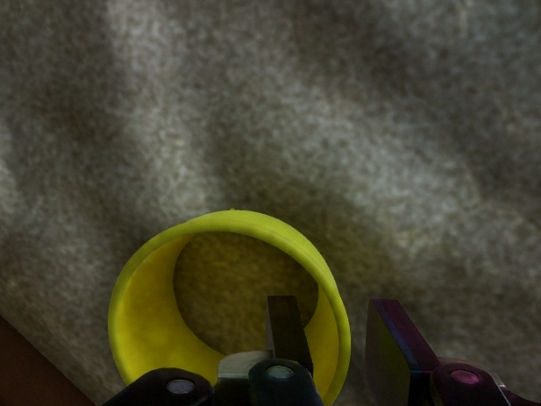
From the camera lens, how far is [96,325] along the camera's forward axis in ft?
0.656

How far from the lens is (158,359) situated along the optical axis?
18.3 cm

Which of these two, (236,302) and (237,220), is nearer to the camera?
(237,220)

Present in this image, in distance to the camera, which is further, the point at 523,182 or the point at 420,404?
the point at 523,182

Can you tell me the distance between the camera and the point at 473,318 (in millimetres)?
184

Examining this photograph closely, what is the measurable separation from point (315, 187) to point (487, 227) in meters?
0.044

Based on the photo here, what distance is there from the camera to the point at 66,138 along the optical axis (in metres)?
0.187

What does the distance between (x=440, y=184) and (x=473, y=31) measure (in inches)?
1.50

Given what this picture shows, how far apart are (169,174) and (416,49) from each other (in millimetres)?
72

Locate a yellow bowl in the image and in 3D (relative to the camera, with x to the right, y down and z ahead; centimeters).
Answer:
(162, 338), at (-3.0, 3.8, 18.8)

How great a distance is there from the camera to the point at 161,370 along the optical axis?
0.407ft

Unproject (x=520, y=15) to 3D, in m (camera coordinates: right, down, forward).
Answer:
(0.058, -0.044, 0.163)

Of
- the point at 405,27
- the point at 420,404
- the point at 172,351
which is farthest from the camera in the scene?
the point at 172,351

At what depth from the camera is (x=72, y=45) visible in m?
0.179

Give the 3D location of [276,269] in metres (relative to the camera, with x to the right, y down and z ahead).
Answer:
(0.002, 0.018, 0.189)

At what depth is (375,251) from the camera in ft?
0.591

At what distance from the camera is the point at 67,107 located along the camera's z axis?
7.24 inches

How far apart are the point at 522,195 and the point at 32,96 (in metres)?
0.132
